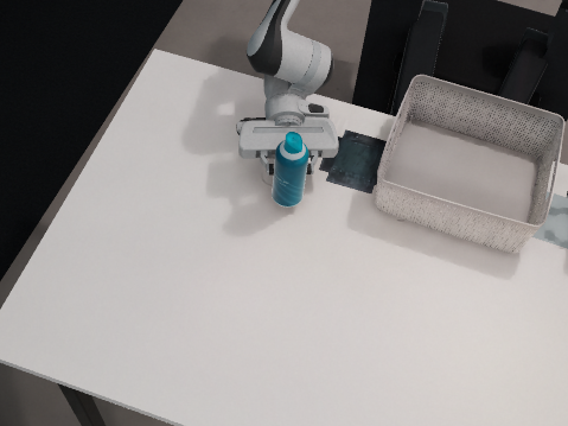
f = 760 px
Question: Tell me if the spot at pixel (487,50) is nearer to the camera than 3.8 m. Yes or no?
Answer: Yes.

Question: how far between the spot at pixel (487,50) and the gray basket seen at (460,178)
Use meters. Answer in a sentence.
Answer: A straight line from the spot at pixel (487,50) to the gray basket seen at (460,178) would be 0.80 m long.

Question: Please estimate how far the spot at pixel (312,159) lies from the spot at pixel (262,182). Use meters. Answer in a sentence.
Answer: Going straight from the spot at pixel (312,159) to the spot at pixel (262,182) covers 0.15 m.

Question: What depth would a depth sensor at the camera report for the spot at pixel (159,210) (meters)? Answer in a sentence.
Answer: The spot at pixel (159,210) lies at roughly 1.57 m from the camera.

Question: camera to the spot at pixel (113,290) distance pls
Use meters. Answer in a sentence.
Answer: Along the camera's viewing axis, the spot at pixel (113,290) is 1.47 m out.

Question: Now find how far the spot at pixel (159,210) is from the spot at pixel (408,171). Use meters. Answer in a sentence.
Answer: Taking depth into account, the spot at pixel (408,171) and the spot at pixel (159,210) are 0.54 m apart.

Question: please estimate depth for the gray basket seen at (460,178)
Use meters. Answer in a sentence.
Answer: The depth of the gray basket seen at (460,178) is 1.64 m.

